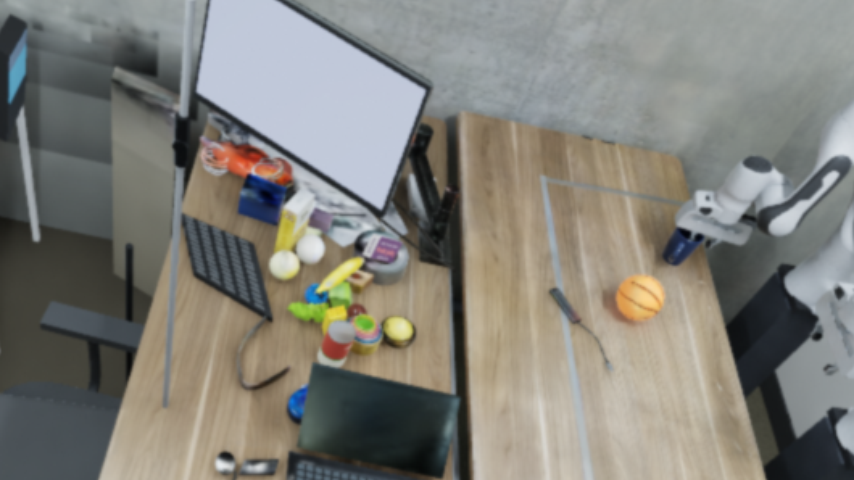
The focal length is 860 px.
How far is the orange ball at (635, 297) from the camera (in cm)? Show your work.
Physical span ≈ 11.8 cm
Edges: (617, 297), (665, 297)
Apparent span = 665 − 617 = 48 px
Distance from the camera = focal length × physical span ÷ apparent span = 860 × 11.8 ÷ 48 = 211.4 cm
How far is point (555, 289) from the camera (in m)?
2.236
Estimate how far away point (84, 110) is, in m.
2.667
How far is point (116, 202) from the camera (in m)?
2.742
